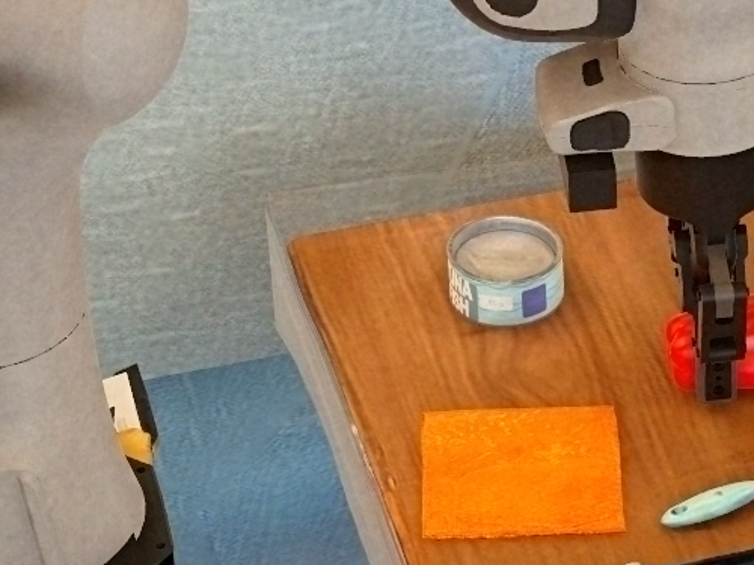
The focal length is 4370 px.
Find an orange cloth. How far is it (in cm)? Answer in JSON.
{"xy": [546, 457], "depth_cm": 234.9}
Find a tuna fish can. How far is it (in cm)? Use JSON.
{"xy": [508, 252], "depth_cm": 246.2}
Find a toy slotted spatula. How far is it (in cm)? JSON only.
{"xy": [735, 499], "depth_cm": 230.0}
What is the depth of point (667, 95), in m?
2.244
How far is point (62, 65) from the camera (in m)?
2.012
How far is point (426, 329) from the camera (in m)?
2.448
